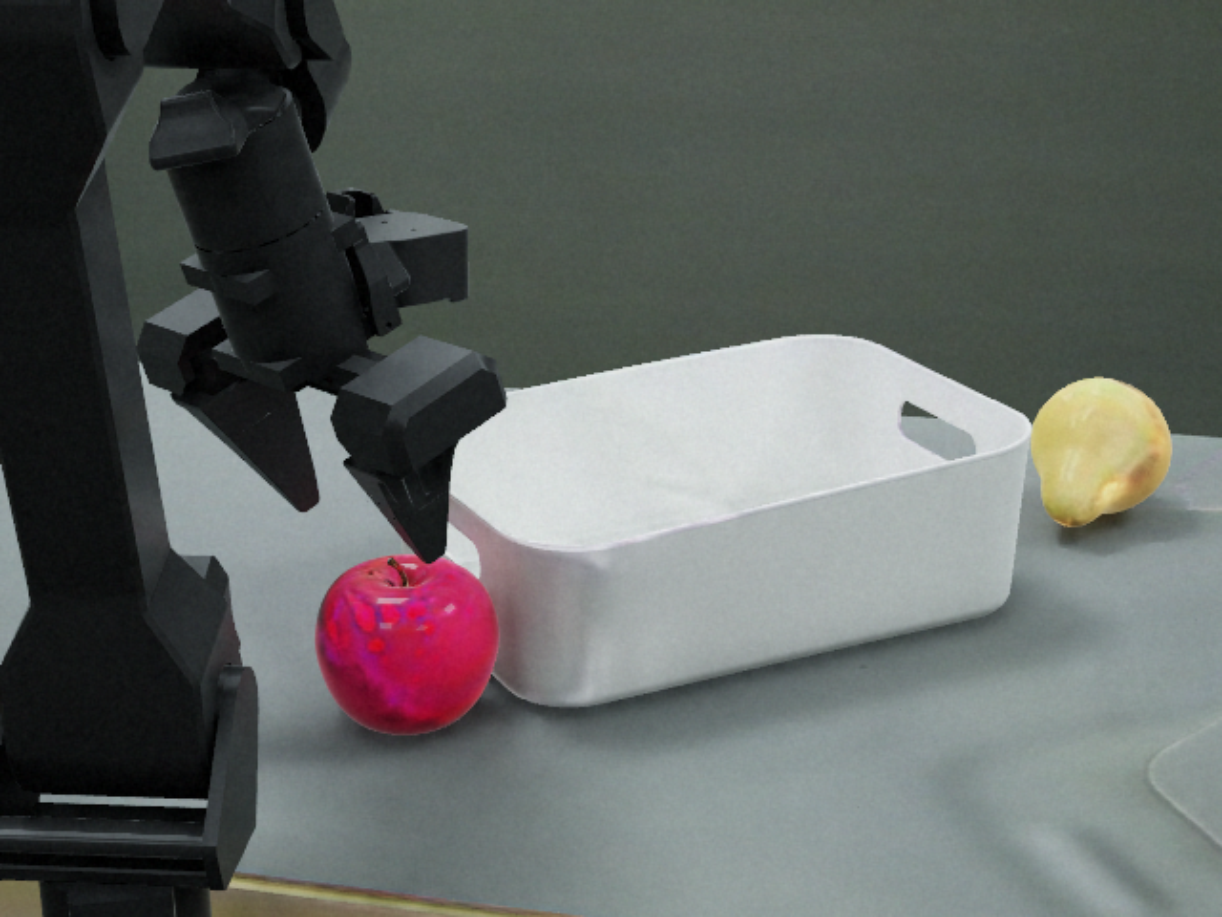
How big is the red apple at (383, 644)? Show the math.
Actual size ≈ 8.1 cm
Edges: (315, 644), (498, 644)
Apparent size = 498 - 315 = 183 px
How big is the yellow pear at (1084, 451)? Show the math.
Actual size ≈ 7.2 cm
Edges: (1037, 467), (1166, 424)
Apparent size = sqrt((1166 - 1037)^2 + (467 - 424)^2) = 136 px
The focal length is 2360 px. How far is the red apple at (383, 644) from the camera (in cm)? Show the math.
Distance = focal length * actual size / apparent size = 2360 * 8.1 / 183 = 104.5 cm
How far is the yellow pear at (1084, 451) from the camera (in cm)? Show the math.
Distance = focal length * actual size / apparent size = 2360 * 7.2 / 136 = 124.9 cm
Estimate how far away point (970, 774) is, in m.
1.020
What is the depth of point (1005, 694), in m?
1.093
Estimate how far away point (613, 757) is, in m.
1.038
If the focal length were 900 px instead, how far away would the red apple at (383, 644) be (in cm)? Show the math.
Distance = focal length * actual size / apparent size = 900 * 8.1 / 183 = 39.8 cm
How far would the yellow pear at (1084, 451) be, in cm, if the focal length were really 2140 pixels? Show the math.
Distance = focal length * actual size / apparent size = 2140 * 7.2 / 136 = 113.3 cm
